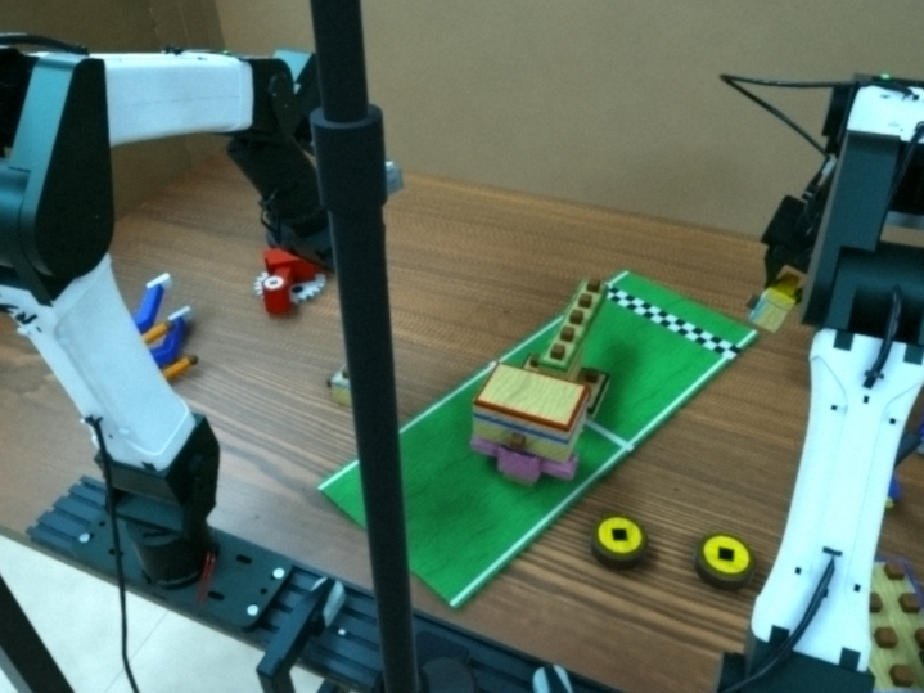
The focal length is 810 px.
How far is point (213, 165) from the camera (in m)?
1.385
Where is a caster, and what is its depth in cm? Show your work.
Position in the image: (722, 558)
Edge pixels: (715, 588), (733, 534)
Apparent size = √((733 - 715)² + (588 - 534)²) = 57 px
Actual size ≈ 5.3 cm
Depth = focal length × actual size / apparent size = 810 × 5.3 / 57 = 75.3 cm
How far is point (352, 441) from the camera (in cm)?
86.7
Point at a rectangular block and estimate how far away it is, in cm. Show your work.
Position in the image: (513, 387)
Edge pixels: (483, 385), (580, 413)
Apparent size = √((580 - 483)² + (413 - 385)²) = 101 px
Actual size ≈ 9.7 cm
Depth = focal length × actual size / apparent size = 810 × 9.7 / 101 = 77.8 cm
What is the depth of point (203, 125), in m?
0.595
